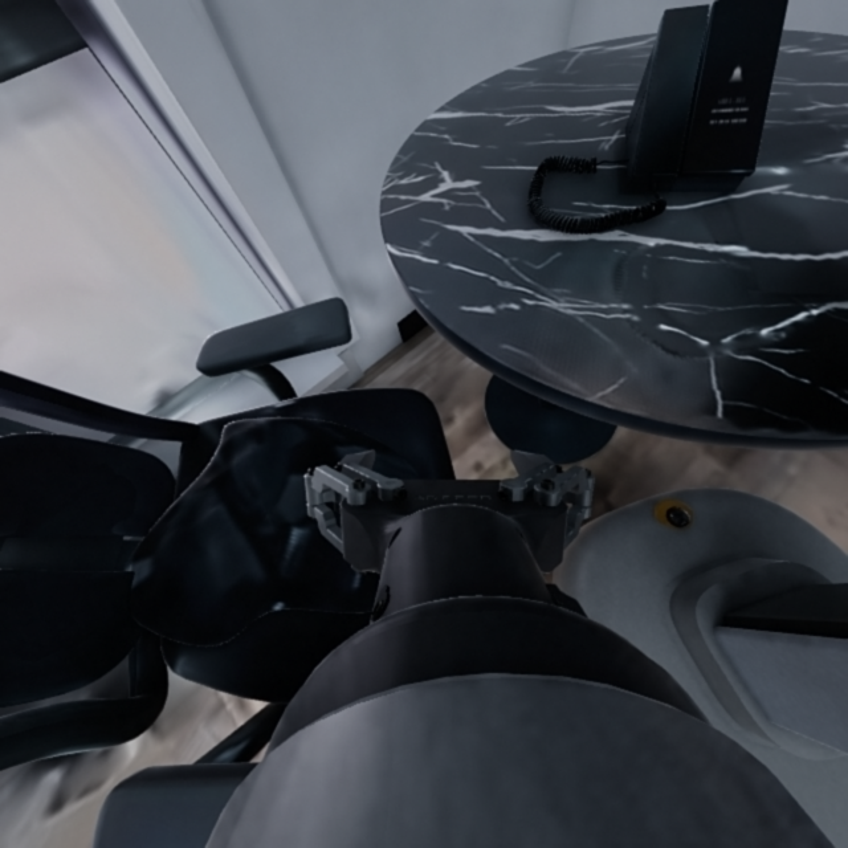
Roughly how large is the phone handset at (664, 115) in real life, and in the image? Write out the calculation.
Real size: about 19.6 cm
Edges: (652, 180), (685, 6)
Size in the image = sqrt((685 - 652)^2 + (180 - 6)^2) = 177 px
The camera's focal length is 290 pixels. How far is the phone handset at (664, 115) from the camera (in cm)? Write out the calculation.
Depth = focal length * real size / size in the image = 290 * 19.6 / 177 = 32.1 cm
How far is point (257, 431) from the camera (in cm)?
57.0
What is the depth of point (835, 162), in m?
0.34
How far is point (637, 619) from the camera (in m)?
0.55
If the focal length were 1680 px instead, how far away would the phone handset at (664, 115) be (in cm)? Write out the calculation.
Depth = focal length * real size / size in the image = 1680 * 19.6 / 177 = 186.0 cm
